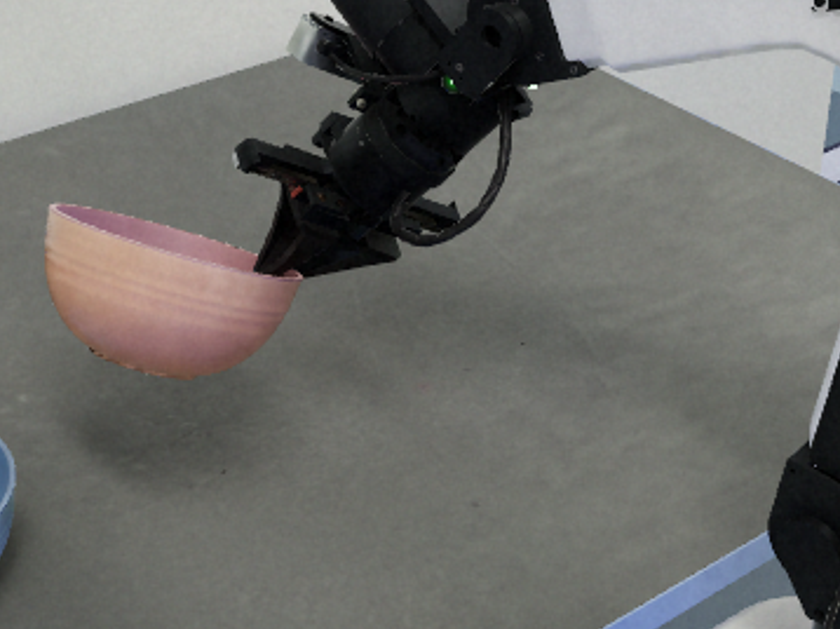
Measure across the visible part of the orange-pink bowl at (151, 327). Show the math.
Real size ≈ 13.0 cm
Opposite edges: (44, 267), (273, 333)
Apparent size = √((273 − 44)² + (333 − 267)²) = 238 px
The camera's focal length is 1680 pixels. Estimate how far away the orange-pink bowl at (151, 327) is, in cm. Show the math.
Depth = focal length × real size ÷ apparent size = 1680 × 13.0 ÷ 238 = 91.8 cm
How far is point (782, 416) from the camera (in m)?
1.122
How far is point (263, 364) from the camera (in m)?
1.172
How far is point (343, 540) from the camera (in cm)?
101.2
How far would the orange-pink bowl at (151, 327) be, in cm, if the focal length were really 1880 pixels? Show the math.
Depth = focal length × real size ÷ apparent size = 1880 × 13.0 ÷ 238 = 102.7 cm
